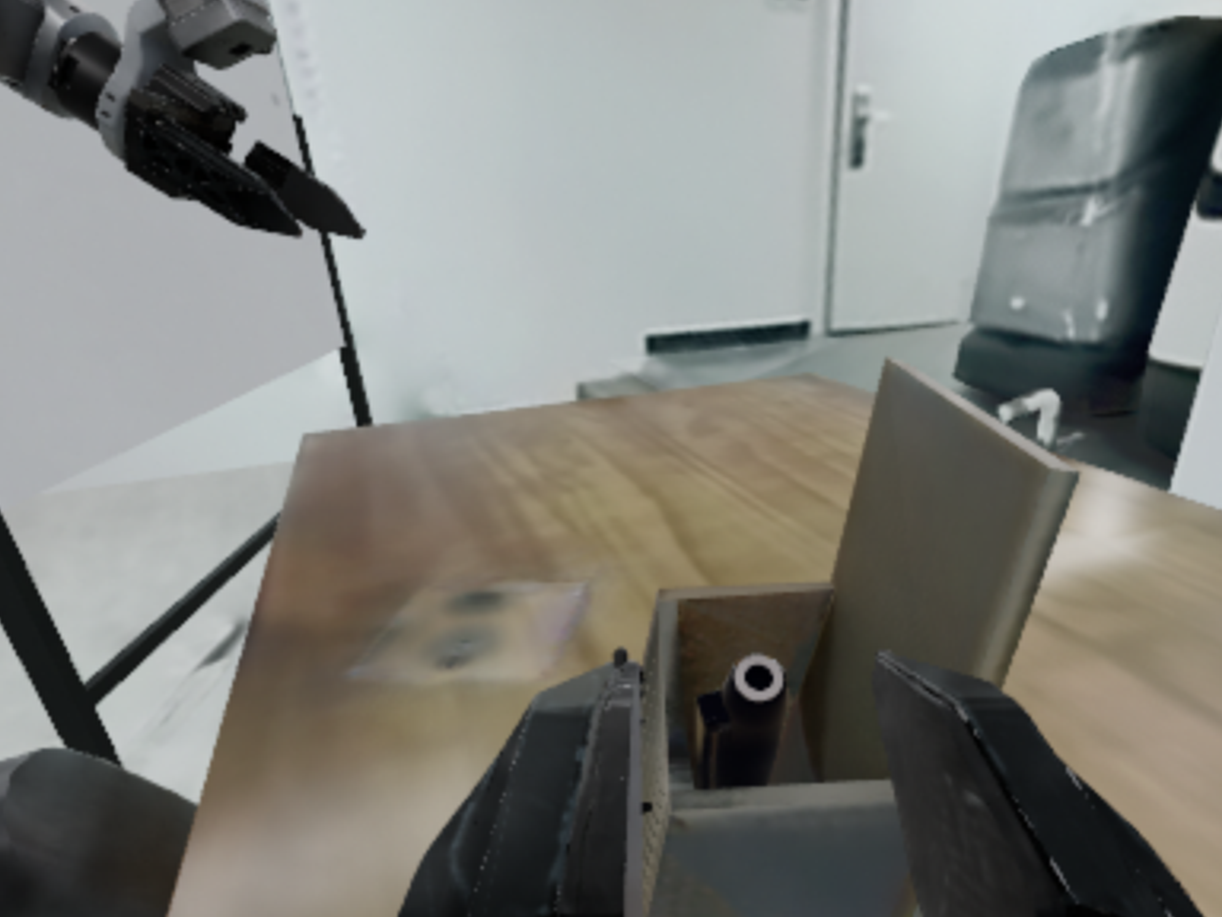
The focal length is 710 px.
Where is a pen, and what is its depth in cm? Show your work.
Position in the image: (752, 724)
Opposite edges: (697, 722), (786, 722)
Size in the image = 786 - 697 = 89 px
Real size ≈ 1.3 cm
Distance from the camera = focal length * real size / size in the image = 710 * 1.3 / 89 = 10.4 cm
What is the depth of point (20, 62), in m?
0.372
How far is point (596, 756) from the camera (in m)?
0.066
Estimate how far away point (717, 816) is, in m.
0.123
